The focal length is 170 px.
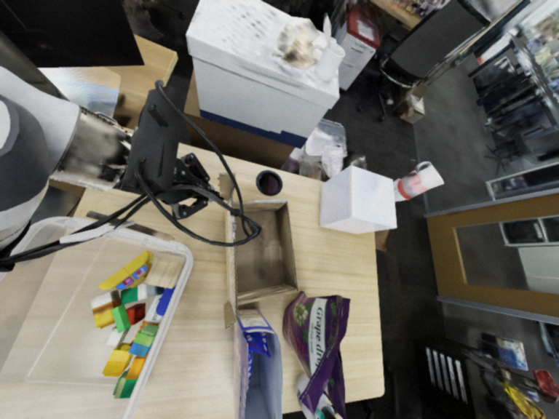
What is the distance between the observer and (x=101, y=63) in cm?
51.2

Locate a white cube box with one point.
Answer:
(356, 190)

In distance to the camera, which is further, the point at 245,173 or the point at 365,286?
the point at 365,286

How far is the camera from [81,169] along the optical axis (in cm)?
17.8

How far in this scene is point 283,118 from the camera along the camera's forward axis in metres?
0.706

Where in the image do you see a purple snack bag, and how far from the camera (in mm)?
(315,352), 358 mm

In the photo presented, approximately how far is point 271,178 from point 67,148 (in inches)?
37.46

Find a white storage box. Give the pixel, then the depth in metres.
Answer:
(274,114), 0.692 metres

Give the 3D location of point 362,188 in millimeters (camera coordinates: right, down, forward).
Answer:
(239, -62, 488)

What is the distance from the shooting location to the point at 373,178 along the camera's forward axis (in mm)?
513

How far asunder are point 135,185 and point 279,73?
0.573 meters

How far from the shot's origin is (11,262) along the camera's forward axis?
0.130 m

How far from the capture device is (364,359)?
53.4 cm

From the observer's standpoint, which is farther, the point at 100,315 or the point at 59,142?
the point at 100,315

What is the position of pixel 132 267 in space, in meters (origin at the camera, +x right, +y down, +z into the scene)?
(-0.303, 0.120, 0.349)

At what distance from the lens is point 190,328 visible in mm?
409

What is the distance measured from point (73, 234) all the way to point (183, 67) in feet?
6.683

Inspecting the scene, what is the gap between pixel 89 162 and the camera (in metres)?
0.179

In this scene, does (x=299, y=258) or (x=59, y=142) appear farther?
(x=299, y=258)

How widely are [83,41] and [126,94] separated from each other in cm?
15.9
